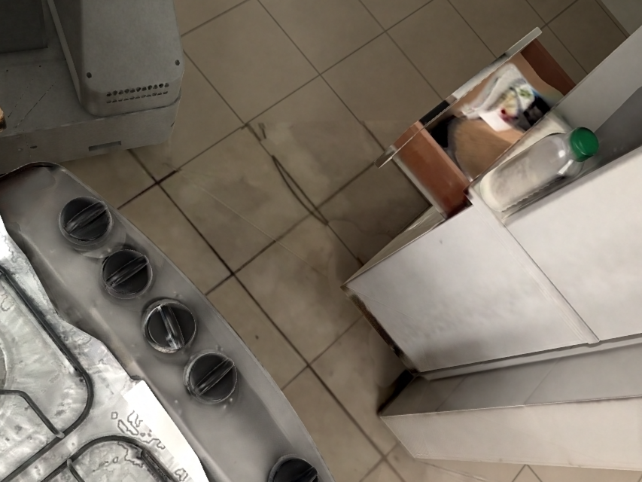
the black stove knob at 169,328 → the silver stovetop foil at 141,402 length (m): 0.075
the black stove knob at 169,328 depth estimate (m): 0.617
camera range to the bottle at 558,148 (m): 0.884
